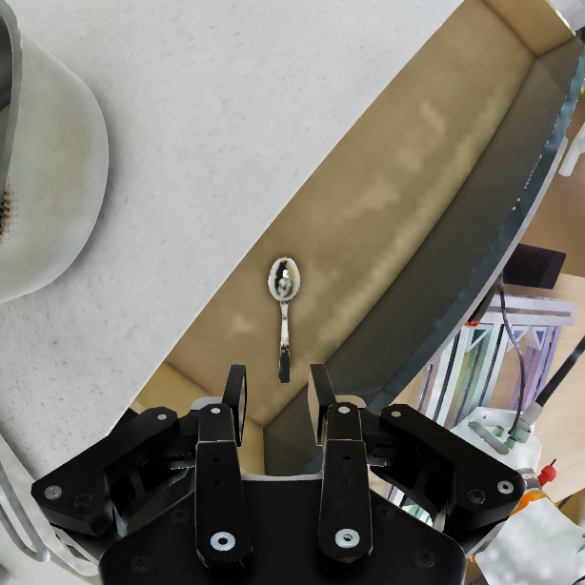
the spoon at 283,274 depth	35.9 centimetres.
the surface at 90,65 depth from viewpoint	14.9 centimetres.
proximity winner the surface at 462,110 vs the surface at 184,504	The surface at 184,504.
